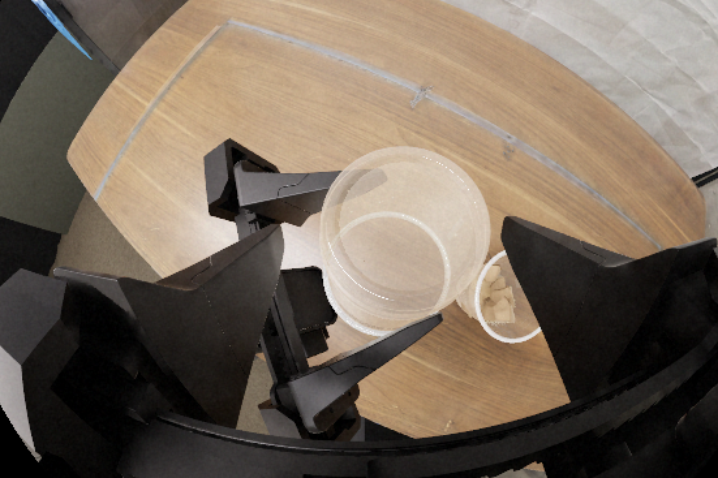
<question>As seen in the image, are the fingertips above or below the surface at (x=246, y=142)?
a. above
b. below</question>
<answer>b. below</answer>
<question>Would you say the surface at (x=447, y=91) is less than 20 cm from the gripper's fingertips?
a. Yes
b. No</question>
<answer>b. No</answer>
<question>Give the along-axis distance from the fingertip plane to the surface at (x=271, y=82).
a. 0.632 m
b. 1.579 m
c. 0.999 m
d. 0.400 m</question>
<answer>d. 0.400 m</answer>
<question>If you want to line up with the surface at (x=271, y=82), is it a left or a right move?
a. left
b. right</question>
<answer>a. left</answer>
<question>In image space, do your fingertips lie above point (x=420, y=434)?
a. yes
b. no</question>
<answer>a. yes</answer>
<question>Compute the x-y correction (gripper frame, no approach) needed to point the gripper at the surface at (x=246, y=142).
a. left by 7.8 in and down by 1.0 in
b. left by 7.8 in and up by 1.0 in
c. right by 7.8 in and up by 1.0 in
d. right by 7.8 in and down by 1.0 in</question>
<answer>a. left by 7.8 in and down by 1.0 in</answer>
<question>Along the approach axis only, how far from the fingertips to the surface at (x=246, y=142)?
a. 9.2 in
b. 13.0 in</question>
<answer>b. 13.0 in</answer>
